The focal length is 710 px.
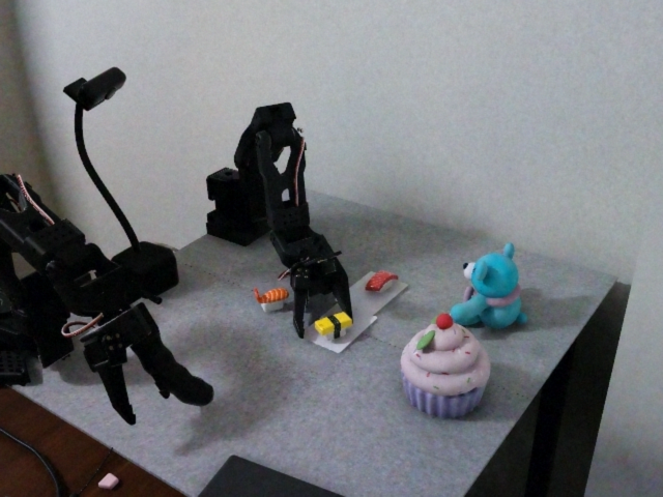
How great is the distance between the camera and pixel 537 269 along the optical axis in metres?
1.000

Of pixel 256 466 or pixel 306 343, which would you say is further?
pixel 306 343

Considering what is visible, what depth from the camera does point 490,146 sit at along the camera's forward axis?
1.024 metres

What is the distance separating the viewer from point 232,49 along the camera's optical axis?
4.026 feet

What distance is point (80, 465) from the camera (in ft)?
2.336

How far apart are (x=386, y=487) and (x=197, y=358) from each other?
0.949ft

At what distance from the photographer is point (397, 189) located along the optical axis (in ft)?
3.785

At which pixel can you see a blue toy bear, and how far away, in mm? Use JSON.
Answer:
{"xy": [501, 272], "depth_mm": 845}

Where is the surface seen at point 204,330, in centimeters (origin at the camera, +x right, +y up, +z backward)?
(-15.9, -10.3, -89.5)

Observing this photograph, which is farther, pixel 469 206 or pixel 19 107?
pixel 19 107

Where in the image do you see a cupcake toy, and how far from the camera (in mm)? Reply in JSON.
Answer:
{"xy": [440, 387], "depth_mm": 725}

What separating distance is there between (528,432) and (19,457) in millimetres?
824

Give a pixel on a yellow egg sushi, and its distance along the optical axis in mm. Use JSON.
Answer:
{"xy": [333, 325], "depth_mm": 854}

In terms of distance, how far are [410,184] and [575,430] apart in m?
0.480

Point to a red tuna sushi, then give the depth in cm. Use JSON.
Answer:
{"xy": [379, 280], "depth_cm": 94.6}

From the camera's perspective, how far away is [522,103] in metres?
0.968

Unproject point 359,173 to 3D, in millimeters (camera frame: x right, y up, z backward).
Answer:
(47, 125, -1184)

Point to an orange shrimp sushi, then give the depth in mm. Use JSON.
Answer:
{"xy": [274, 300], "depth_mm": 916}

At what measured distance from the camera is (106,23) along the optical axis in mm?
1387

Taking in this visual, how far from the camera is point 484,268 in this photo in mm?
832

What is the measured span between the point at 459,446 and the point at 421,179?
0.506 meters

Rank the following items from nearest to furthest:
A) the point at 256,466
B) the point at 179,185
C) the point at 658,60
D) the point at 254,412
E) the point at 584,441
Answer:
the point at 256,466
the point at 254,412
the point at 658,60
the point at 584,441
the point at 179,185
